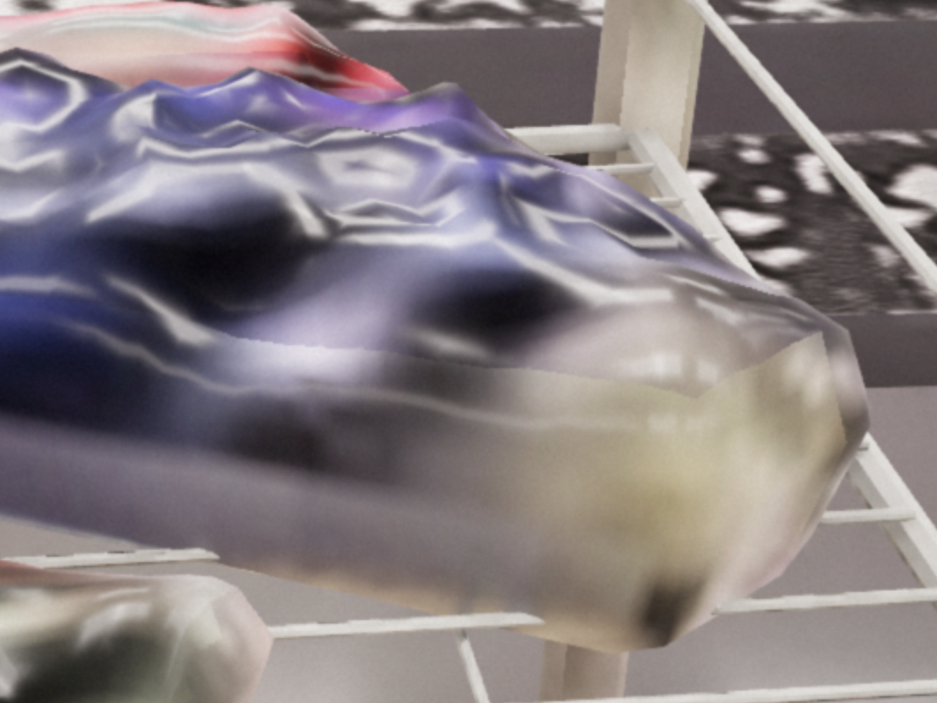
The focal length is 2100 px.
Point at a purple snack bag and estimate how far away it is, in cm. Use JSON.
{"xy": [81, 351], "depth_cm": 31.7}
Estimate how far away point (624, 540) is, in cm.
29.7
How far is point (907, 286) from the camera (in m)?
1.878
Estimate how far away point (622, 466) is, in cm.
29.3
